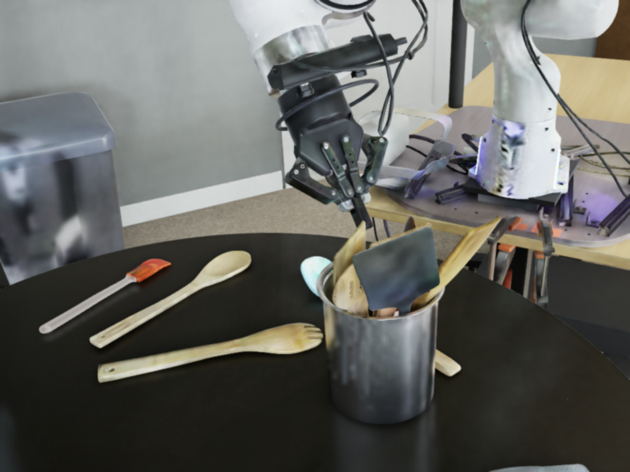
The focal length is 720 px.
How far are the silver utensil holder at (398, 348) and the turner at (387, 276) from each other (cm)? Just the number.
12.8

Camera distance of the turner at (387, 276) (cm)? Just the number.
68.9

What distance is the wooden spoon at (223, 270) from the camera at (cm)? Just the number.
115.0

